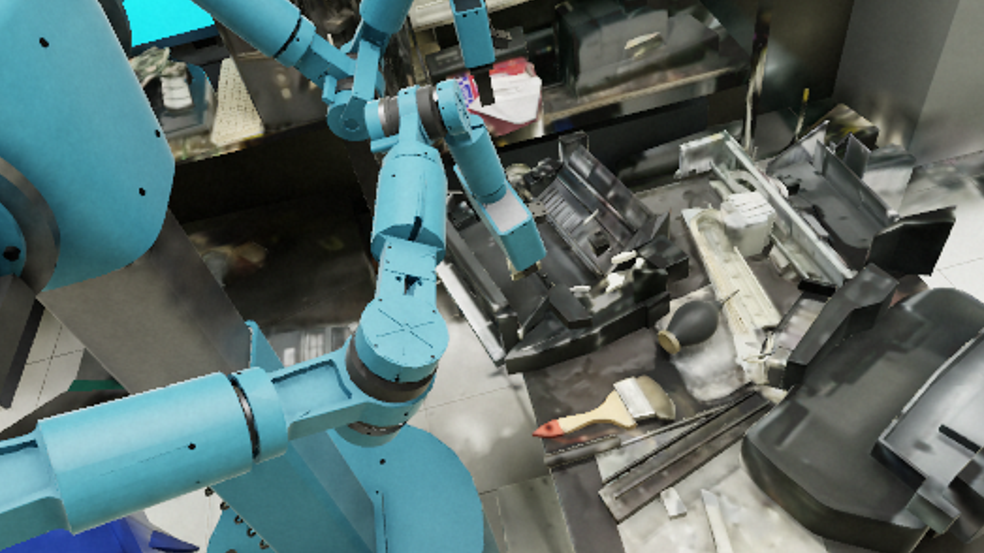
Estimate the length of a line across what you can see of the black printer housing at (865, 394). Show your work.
Real span ≈ 31.6 cm
Endpoints: (827, 539), (896, 280)
Span in pixels = sqrt((896 - 827)^2 + (539 - 280)^2) = 268 px
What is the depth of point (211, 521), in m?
1.740
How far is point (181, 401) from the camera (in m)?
0.495
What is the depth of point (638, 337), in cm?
98.7
